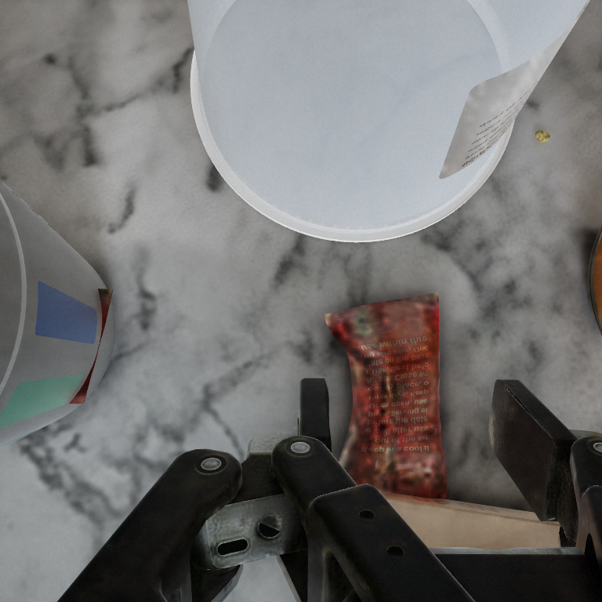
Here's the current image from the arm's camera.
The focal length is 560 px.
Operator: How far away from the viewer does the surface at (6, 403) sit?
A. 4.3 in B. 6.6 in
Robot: A.
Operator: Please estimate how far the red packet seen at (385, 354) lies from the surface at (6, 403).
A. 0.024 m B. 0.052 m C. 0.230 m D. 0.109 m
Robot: D.
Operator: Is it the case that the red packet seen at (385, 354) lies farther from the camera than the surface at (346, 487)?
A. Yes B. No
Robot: A.
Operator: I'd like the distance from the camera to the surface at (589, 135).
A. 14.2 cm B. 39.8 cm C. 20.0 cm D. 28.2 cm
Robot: C.
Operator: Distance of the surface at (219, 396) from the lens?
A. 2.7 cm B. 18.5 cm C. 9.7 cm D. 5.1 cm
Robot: B.
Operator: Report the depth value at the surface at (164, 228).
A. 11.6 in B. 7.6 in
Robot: B.
